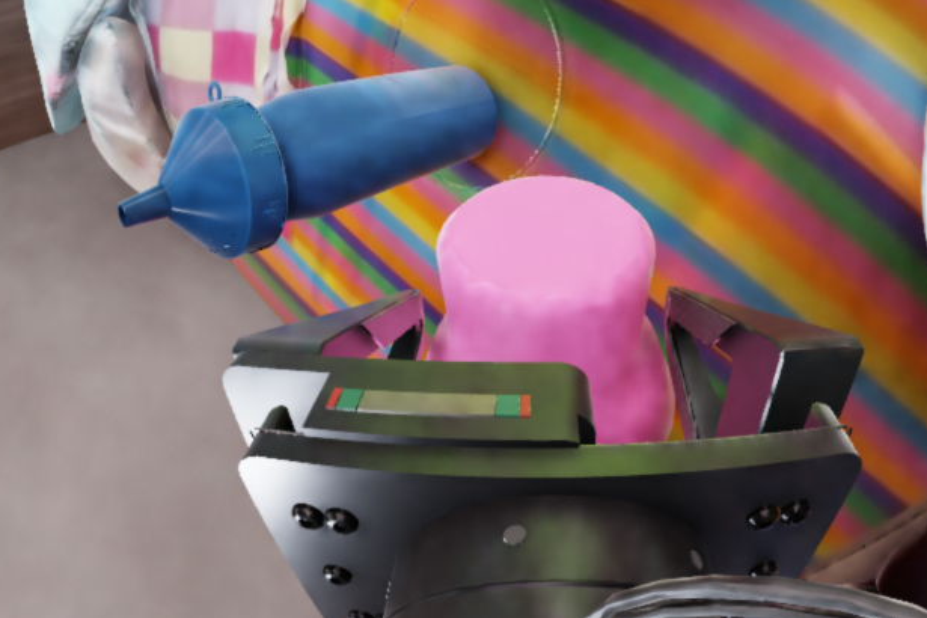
Which side would I find the blue bottle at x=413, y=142 on relative to my fingers, left or right? Left.
Test item: indicate whether the blue funnel at x=235, y=190 is located left or right of the gripper. Left.
What is the depth value of the blue bottle in mm? 308 millimeters.
